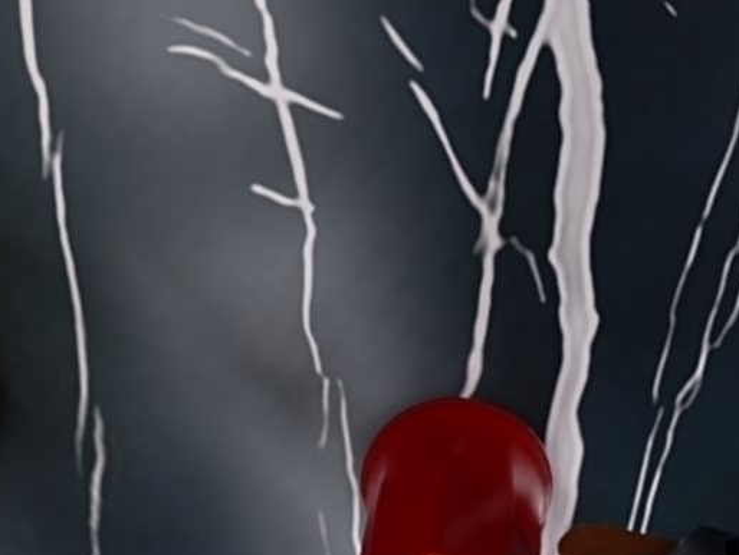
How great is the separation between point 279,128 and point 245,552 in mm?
165

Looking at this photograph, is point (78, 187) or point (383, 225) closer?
point (383, 225)

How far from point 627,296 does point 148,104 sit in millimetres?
169

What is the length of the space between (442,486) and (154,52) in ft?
0.527

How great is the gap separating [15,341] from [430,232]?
156mm

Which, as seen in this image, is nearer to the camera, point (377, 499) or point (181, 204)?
point (377, 499)

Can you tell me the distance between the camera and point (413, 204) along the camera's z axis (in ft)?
0.639

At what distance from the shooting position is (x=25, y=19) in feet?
0.695

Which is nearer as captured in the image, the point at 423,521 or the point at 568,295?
the point at 423,521

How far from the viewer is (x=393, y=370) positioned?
20.6 centimetres

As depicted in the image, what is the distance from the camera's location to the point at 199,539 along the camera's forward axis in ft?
0.774

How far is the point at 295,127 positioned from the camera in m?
0.199

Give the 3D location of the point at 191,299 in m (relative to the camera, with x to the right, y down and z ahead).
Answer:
(-0.058, 0.011, 0.217)

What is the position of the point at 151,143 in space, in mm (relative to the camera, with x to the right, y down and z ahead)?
(-65, -40, 210)

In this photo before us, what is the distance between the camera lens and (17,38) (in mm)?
213

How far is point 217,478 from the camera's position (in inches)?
9.01

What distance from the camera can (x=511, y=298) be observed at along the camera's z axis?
192mm

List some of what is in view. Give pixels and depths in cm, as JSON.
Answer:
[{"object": "red plastic cup", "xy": [424, 495], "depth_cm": 15.7}]
